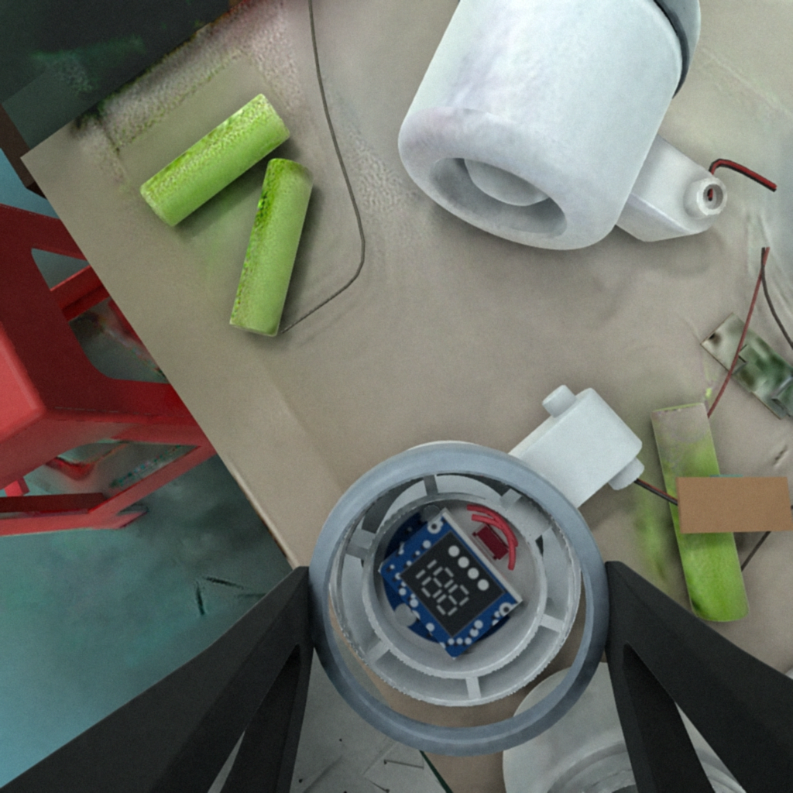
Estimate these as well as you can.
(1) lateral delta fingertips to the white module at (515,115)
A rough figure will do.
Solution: right by 1 centimeter
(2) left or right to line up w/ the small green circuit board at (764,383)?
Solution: right
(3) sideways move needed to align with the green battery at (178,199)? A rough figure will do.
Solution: left by 8 centimeters
